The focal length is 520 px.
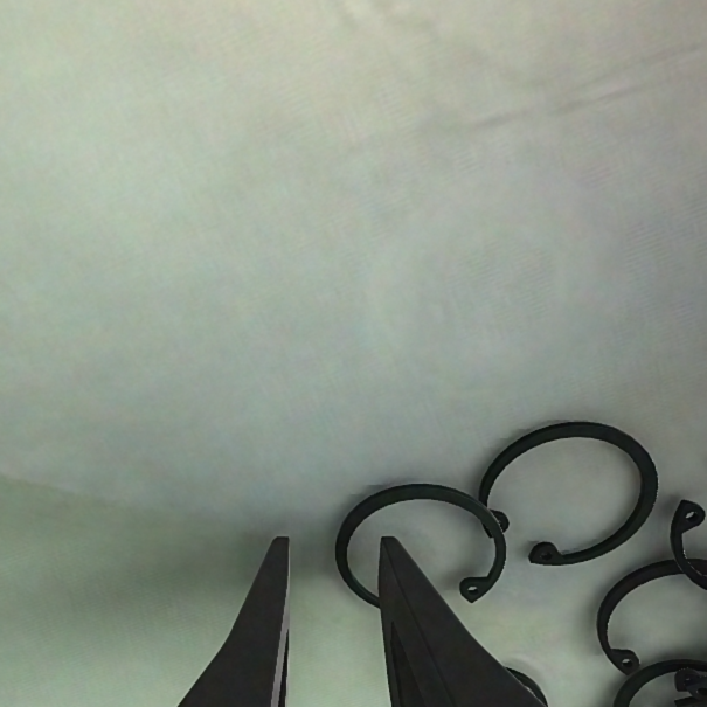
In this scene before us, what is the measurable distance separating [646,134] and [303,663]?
0.450ft

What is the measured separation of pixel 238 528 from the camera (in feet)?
0.388

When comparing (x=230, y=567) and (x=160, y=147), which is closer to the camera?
(x=160, y=147)

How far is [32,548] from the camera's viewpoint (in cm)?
11.6

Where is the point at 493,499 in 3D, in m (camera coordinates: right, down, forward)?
(0.029, 0.029, 0.120)

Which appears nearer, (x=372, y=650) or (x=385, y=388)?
(x=385, y=388)

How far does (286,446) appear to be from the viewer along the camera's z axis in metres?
0.109

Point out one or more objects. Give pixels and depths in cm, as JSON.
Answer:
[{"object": "circlip", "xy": [340, 542], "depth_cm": 12.0}]

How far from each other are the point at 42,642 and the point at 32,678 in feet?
0.045

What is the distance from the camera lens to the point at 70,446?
4.13 inches

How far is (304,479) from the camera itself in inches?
4.47

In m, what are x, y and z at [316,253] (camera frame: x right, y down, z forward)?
(-0.007, -0.018, 0.090)

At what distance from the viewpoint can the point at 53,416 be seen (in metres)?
0.101

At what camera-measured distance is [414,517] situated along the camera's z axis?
12.1cm

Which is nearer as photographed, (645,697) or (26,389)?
(26,389)

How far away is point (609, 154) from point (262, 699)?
0.308 feet

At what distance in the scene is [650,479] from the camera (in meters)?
0.118

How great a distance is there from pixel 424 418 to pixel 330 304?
0.031 metres
